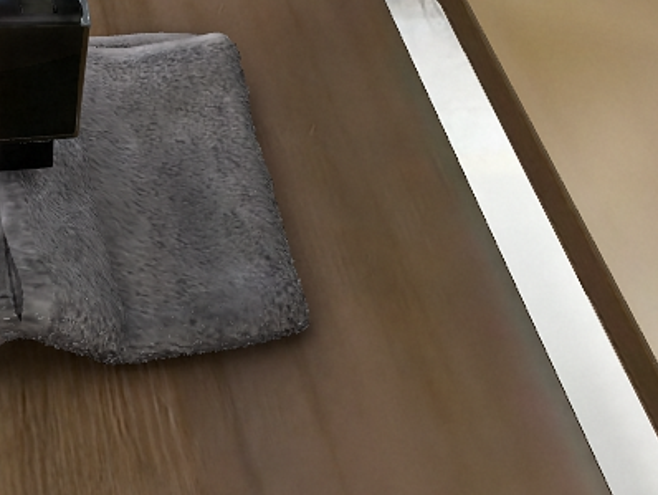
Tell me if the spot at (445, 485) is farther away than the spot at (450, 196). Answer: nope
In this image, which is closer: the spot at (114, 365) or the spot at (390, 136)? Answer: the spot at (114, 365)
From the camera's point of view, is the spot at (612, 389) or the gray cloth @ (124, 217) farther away? Answer: the spot at (612, 389)
Can you tell how far the spot at (541, 101) is from the camera (mm)? Answer: about 343 mm
